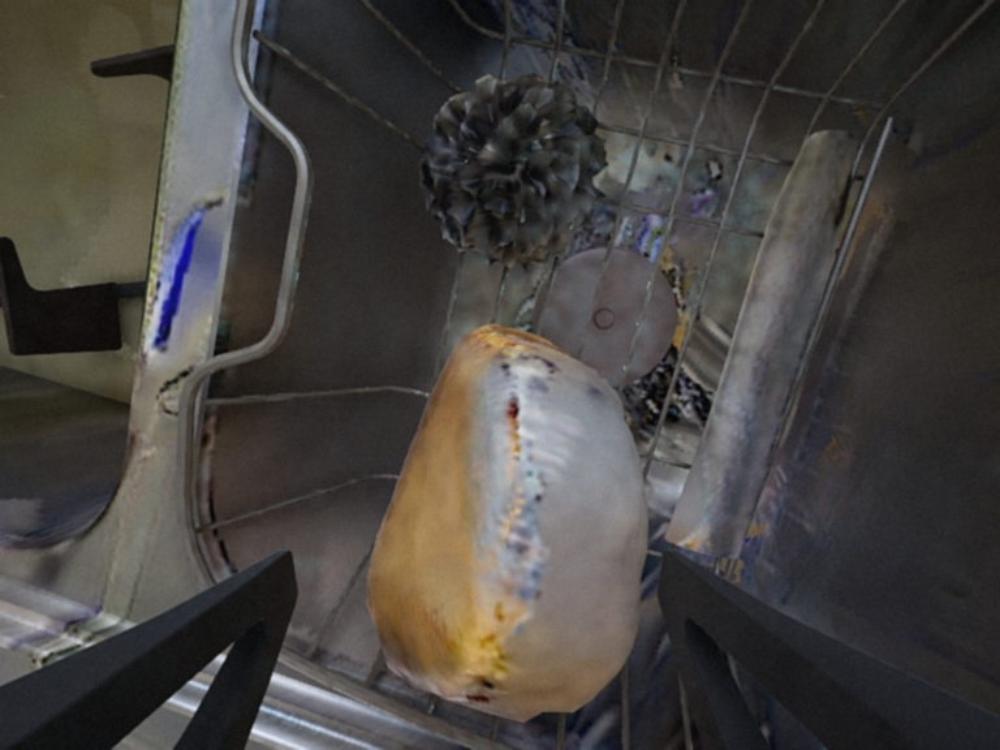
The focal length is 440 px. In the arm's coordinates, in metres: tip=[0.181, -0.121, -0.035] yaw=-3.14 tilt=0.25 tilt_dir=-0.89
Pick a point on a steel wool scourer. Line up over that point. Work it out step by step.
Steel wool scourer: pixel (527, 186)
Going straight down, the gripper lands at: (485, 552)
Offset right in the picture ≈ 0.002 m
Offset up in the picture ≈ 0.115 m
Picture right, in the arm's axes = (cos(yaw), sin(yaw)) = (cos(-3.14), sin(-3.14)) = (-1.000, -0.002)
Picture up, in the arm's axes = (-sin(yaw), cos(yaw)) = (0.002, -1.000)
Move = offset right · picture right + offset up · picture up = 0.002 · (-1.000, -0.002) + 0.115 · (0.002, -1.000) = (-0.002, -0.115) m
New position = tip + move = (0.181, -0.121) + (-0.002, -0.115) = (0.179, -0.236) m
Length of the move = √((-0.002)² + (-0.115)²) = 0.115 m
Lined up before moving (within 0.02 m)? 0.115 ≥ 0.02, so no
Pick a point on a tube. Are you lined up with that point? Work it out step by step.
Tube: pixel (740, 405)
Going straight down, the gripper lands at: (485, 552)
Offset right in the picture ≈ 0.098 m
Offset up in the picture ≈ 0.025 m
Picture right, in the arm's axes = (cos(yaw), sin(yaw)) = (cos(-3.14), sin(-3.14)) = (-1.000, -0.002)
Picture up, in the arm's axes = (-sin(yaw), cos(yaw)) = (0.002, -1.000)
Move = offset right · picture right + offset up · picture up = 0.098 · (-1.000, -0.002) + 0.025 · (0.002, -1.000) = (-0.098, -0.025) m
New position = tip + move = (0.181, -0.121) + (-0.098, -0.025) = (0.083, -0.146) m
Length of the move = √((-0.098)² + (-0.025)²) = 0.101 m
Lined up (within 0.02 m)? 0.101 ≥ 0.02, so no
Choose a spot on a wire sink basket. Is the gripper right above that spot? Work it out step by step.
Wire sink basket: pixel (866, 184)
Going straight down, the gripper lands at: (485, 552)
Offset right in the picture ≈ 0.148 m
Offset up in the picture ≈ 0.123 m
Picture right, in the arm's axes = (cos(yaw), sin(yaw)) = (cos(-3.14), sin(-3.14)) = (-1.000, -0.002)
Picture up, in the arm's axes = (-sin(yaw), cos(yaw)) = (0.002, -1.000)
Move = offset right · picture right + offset up · picture up = 0.148 · (-1.000, -0.002) + 0.123 · (0.002, -1.000) = (-0.148, -0.123) m
New position = tip + move = (0.181, -0.121) + (-0.148, -0.123) = (0.033, -0.244) m
Length of the move = √((-0.148)² + (-0.123)²) = 0.192 m
Lined up (within 0.02 m)? 0.192 ≥ 0.02, so no
